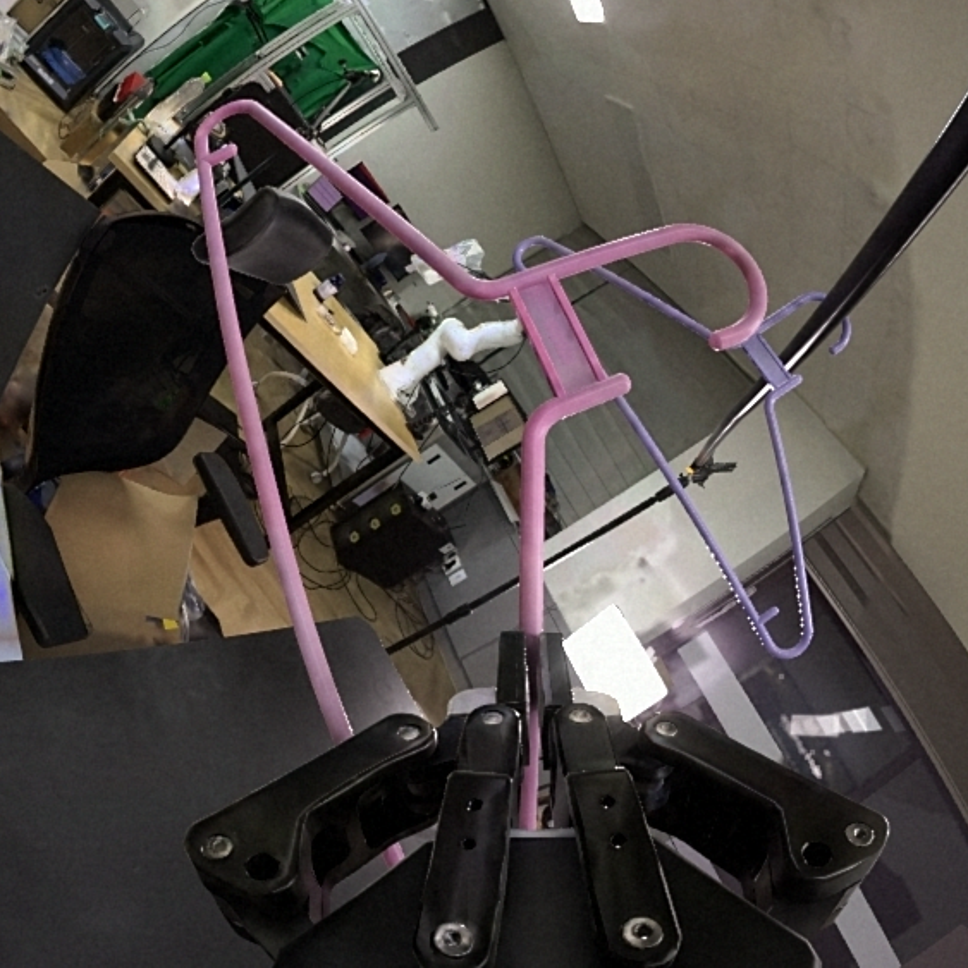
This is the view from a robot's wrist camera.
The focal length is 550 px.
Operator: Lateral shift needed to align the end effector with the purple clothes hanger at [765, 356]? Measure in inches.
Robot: Right by 7.2 inches.
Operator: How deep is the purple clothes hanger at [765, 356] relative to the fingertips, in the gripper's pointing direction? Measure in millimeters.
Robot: 247 millimeters.
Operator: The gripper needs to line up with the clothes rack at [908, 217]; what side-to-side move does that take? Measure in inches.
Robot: Right by 8.0 inches.
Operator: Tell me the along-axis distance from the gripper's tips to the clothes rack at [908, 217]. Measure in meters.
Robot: 0.104 meters.
